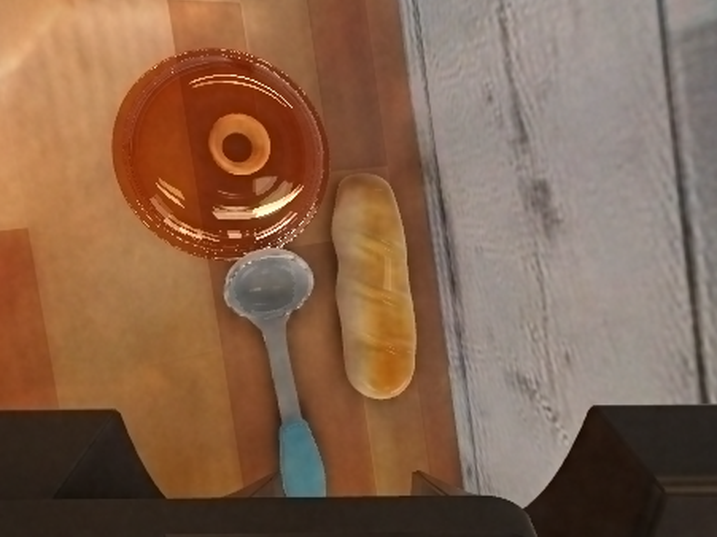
Operator: Which one is closer up, the point at [430, 289] or the grey spoon @ [264, 297]?
Robot: the grey spoon @ [264, 297]
Operator: Which one is closer up, the transparent amber lid @ [245, 185] or the point at [15, 450]?
Robot: the point at [15, 450]
Operator: Which one is closer up, the point at [306, 251] or the point at [224, 166]?
Robot: the point at [224, 166]
Operator: what depth is the point at [369, 253] at
Robot: ~189 mm
Operator: Kindly provide the distance between the point at [306, 251] and the transparent amber lid @ [245, 185].
Robot: ~43 mm
Operator: The point at [104, 242] and the point at [15, 450]: distance?
Robot: ~145 mm
